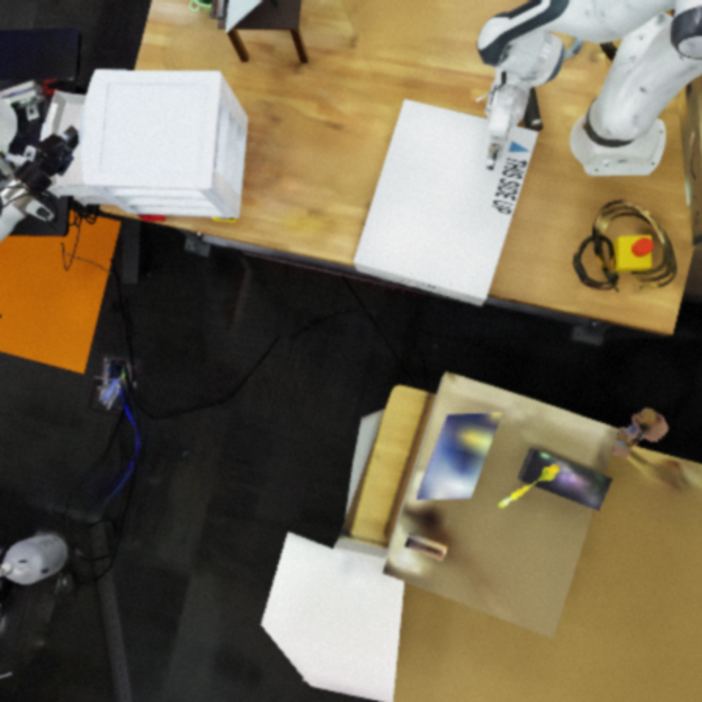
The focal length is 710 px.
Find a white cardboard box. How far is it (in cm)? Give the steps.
Pixel: (437, 174)
Edge pixels: (417, 288), (471, 115)
Apparent size = sqrt((471 - 417)**2 + (288 - 115)**2) = 181 px
True size ~ 43.3 cm
Depth = focal length * true size / apparent size = 710 * 43.3 / 181 = 169.9 cm
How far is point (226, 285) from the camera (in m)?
2.647
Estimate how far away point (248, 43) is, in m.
1.926
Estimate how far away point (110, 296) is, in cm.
271.2
